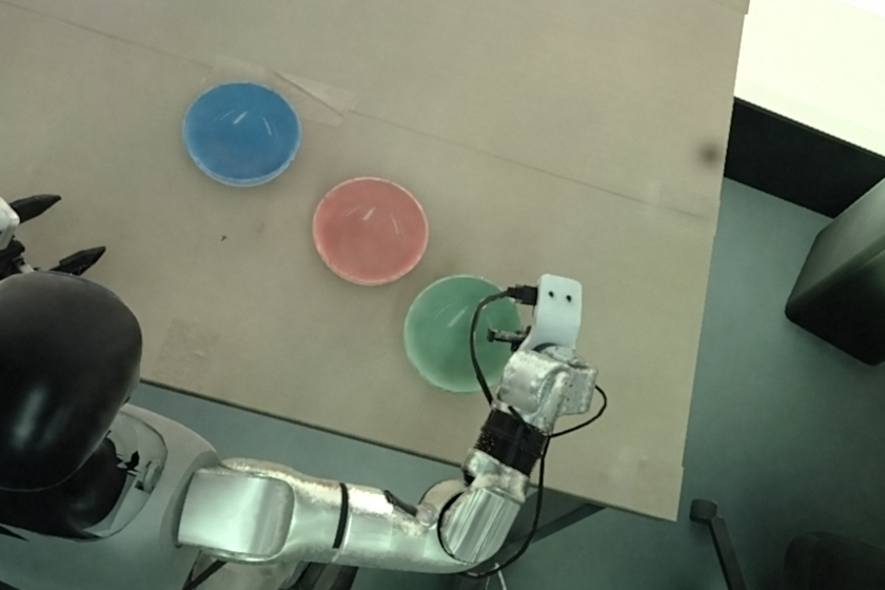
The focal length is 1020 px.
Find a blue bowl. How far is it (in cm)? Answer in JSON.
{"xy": [228, 145], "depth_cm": 124.2}
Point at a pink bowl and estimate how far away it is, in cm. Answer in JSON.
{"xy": [374, 246], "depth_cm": 123.8}
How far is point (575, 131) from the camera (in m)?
1.380
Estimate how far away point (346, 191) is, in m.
1.216
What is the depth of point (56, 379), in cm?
62.4
